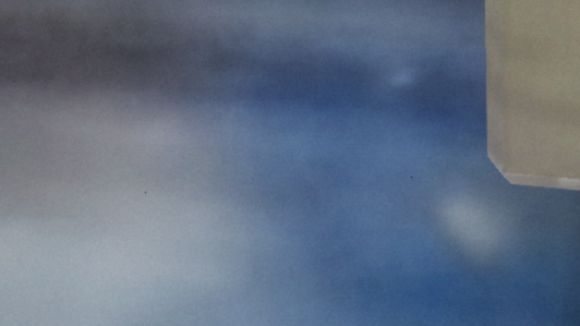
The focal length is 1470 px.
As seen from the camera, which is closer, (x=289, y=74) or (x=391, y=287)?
(x=391, y=287)

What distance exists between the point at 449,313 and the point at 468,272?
1.4 centimetres

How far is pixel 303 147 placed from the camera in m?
0.470

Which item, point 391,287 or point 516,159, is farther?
point 391,287

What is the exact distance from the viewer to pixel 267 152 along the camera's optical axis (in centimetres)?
47.1

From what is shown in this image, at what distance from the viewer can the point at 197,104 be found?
1.581 feet

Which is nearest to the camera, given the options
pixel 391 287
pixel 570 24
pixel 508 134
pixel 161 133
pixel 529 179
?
pixel 570 24

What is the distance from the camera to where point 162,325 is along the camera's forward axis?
44.9 cm

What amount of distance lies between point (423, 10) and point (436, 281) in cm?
9.6

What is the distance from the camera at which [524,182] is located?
0.355 metres

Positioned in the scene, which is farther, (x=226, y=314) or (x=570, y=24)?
(x=226, y=314)

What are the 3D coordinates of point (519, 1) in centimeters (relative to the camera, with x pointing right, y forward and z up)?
(4.4, 28.0, 3.1)

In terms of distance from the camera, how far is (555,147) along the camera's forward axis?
0.331 metres

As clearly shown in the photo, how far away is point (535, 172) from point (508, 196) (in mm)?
110

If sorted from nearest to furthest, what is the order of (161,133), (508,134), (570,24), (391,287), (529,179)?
(570,24) → (508,134) → (529,179) → (391,287) → (161,133)

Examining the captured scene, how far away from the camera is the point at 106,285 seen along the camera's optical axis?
0.457m

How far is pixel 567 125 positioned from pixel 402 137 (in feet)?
0.485

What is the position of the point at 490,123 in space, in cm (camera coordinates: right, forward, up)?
(4.5, 33.2, 0.9)

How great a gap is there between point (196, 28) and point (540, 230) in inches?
5.31

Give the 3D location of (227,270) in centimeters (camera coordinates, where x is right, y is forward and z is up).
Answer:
(-1.9, 45.4, -3.3)

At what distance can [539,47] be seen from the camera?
0.294m

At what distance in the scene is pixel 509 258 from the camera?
1.454ft
